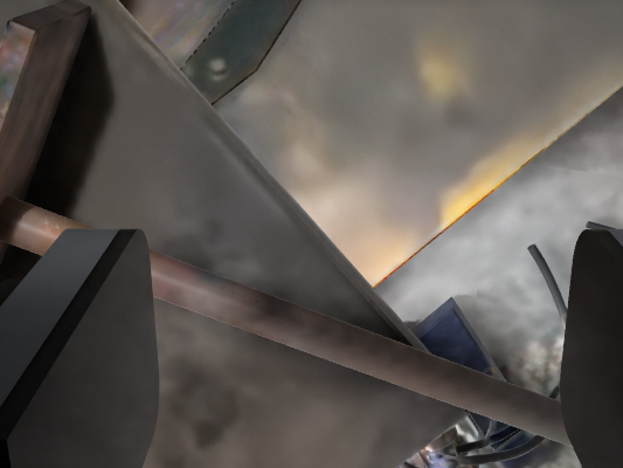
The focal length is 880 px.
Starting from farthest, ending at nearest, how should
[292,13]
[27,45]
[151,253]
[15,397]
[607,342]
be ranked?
1. [292,13]
2. [151,253]
3. [27,45]
4. [607,342]
5. [15,397]

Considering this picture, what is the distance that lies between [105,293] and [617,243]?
4.4 centimetres

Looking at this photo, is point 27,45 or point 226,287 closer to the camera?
point 27,45

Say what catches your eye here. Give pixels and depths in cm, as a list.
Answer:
- black power cables (533, 442): 81.6 cm

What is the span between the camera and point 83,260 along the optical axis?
7.4 cm

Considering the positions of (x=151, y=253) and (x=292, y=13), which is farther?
(x=292, y=13)

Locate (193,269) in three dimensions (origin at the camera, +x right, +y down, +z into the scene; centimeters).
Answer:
(-2.9, 0.9, 21.4)

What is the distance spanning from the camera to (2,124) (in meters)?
0.176

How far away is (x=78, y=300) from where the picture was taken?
0.067 m

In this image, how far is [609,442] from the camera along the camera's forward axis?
75 mm

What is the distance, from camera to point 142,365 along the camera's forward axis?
0.273 ft

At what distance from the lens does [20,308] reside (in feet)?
0.215

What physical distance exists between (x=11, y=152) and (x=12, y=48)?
2.8 centimetres

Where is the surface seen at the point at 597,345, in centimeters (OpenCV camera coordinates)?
(2.6, 1.0, 7.8)

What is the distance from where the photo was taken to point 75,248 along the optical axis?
77 millimetres

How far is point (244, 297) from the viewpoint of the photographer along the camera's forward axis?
0.214 metres

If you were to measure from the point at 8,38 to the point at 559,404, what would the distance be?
0.161 m

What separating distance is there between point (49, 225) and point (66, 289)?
144mm
